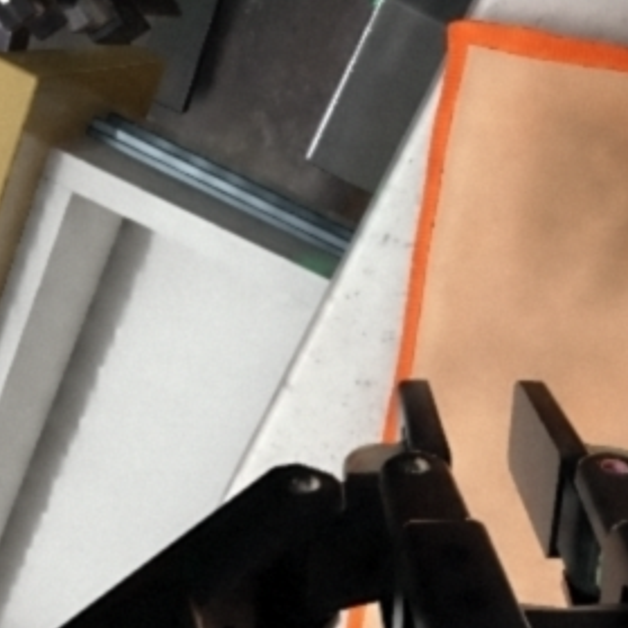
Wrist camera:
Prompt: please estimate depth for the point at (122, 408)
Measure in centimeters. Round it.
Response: 44 cm

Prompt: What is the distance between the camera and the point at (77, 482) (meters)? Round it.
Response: 0.46 m

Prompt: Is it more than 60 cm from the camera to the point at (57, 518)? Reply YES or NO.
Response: NO

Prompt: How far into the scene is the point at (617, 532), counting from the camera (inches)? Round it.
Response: 4 in

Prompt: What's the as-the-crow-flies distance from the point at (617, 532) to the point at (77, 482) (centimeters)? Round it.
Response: 41 cm

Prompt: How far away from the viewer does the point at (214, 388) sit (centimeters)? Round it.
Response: 43 cm

